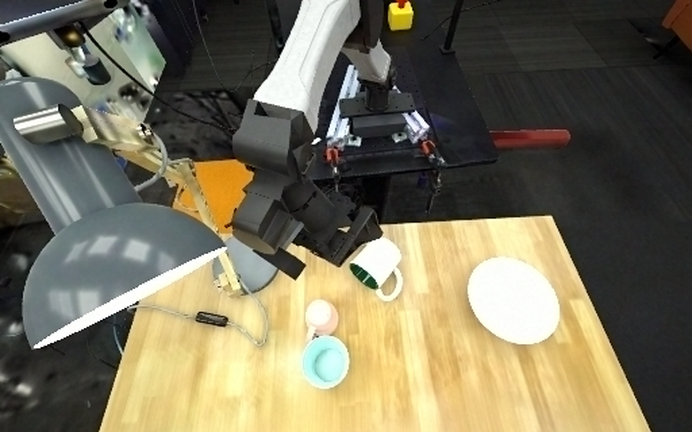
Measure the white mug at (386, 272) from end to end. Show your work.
Actual size ≈ 11.0 cm
Opposite edges: (363, 249), (401, 287)
Apparent size = √((401 − 363)² + (287 − 249)²) = 54 px
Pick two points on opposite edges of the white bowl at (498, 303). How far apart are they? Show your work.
Actual size ≈ 14.6 cm
Opposite edges: (489, 330), (537, 271)
Apparent size = √((537 − 489)² + (330 − 271)²) = 76 px
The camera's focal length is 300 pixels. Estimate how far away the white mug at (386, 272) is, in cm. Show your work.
Distance from the camera = focal length × actual size ÷ apparent size = 300 × 11.0 ÷ 54 = 61.1 cm
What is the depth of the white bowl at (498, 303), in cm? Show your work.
Distance from the camera = focal length × actual size ÷ apparent size = 300 × 14.6 ÷ 76 = 57.6 cm
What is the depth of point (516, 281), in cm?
59.0
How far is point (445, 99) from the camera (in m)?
0.883
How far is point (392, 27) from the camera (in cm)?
105.9
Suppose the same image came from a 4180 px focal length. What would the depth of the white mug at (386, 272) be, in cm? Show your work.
Distance from the camera = focal length × actual size ÷ apparent size = 4180 × 11.0 ÷ 54 = 851.5 cm
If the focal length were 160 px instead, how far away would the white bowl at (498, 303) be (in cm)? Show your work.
Distance from the camera = focal length × actual size ÷ apparent size = 160 × 14.6 ÷ 76 = 30.7 cm
